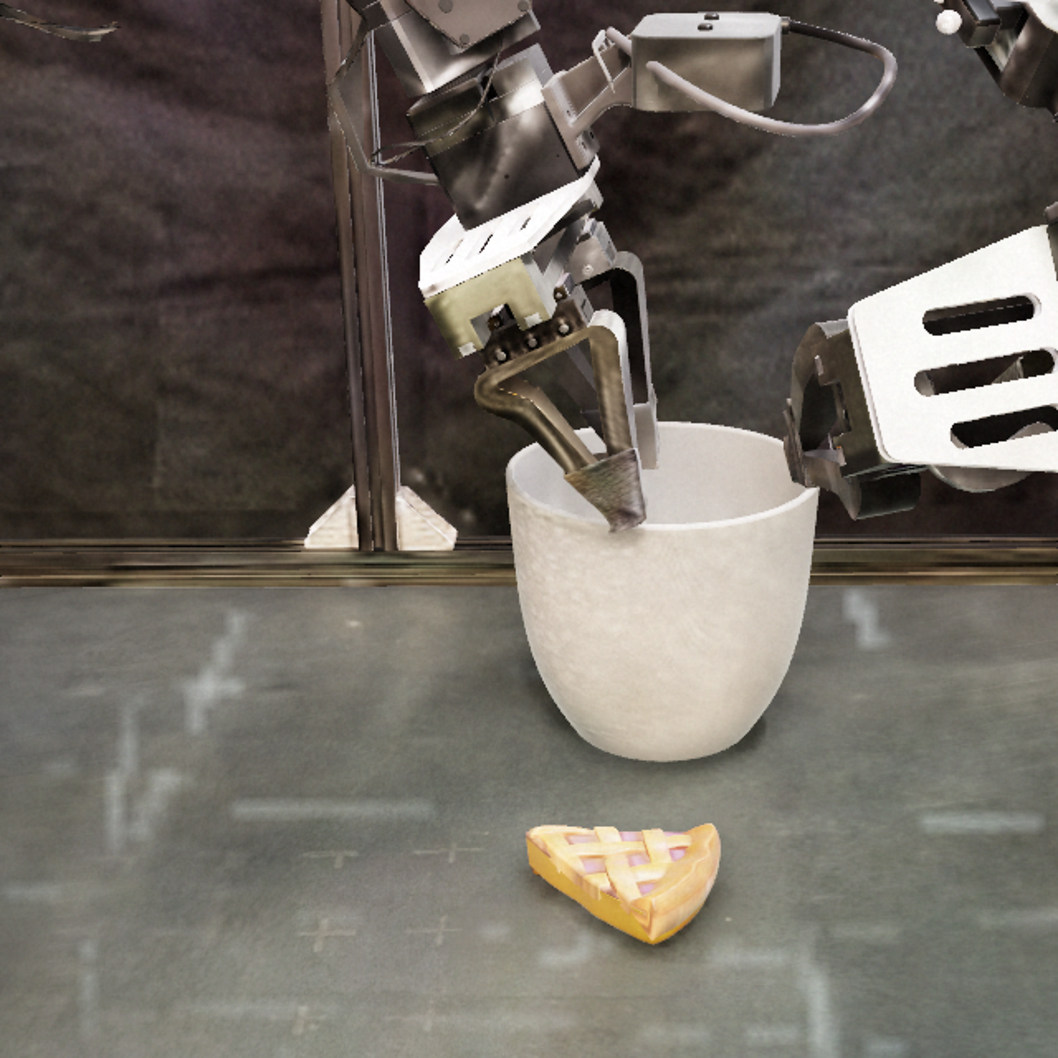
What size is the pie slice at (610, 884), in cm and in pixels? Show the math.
True span ≈ 5.8 cm
Endpoints: (553, 886), (713, 882)
Span in pixels = sqrt((713 - 553)^2 + (886 - 882)^2) = 160 px
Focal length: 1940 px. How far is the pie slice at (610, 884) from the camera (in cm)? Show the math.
Depth = focal length * true span / span in pixels = 1940 * 5.8 / 160 = 70.3 cm
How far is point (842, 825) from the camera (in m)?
0.721
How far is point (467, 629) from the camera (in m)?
0.898
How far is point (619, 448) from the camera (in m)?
0.675
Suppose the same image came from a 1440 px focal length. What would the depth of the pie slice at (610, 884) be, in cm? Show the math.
Depth = focal length * true span / span in pixels = 1440 * 5.8 / 160 = 52.2 cm
